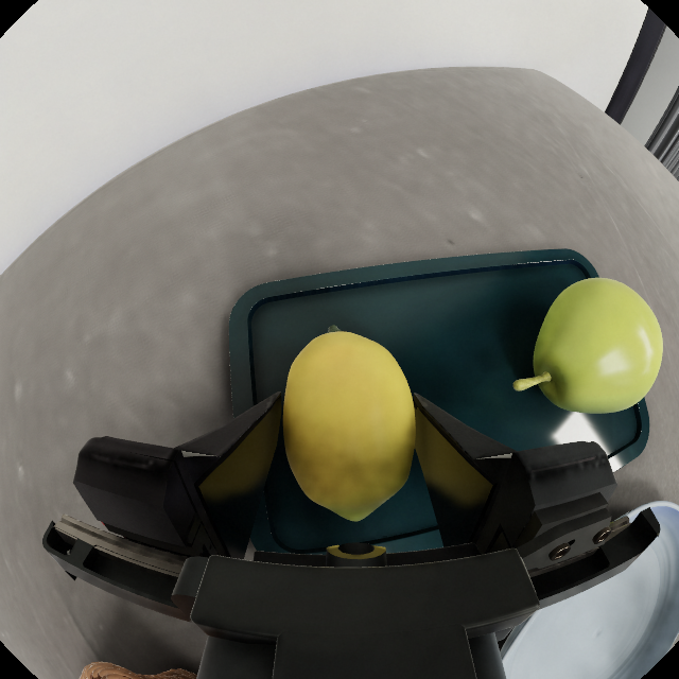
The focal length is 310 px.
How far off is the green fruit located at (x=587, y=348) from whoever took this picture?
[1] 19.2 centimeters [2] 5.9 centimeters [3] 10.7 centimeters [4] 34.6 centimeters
3
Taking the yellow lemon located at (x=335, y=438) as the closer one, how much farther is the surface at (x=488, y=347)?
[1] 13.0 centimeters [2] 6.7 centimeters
2
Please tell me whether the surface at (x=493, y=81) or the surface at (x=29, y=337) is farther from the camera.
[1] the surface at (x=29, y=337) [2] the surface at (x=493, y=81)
2
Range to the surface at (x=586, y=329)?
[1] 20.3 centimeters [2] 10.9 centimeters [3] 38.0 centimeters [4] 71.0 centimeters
2
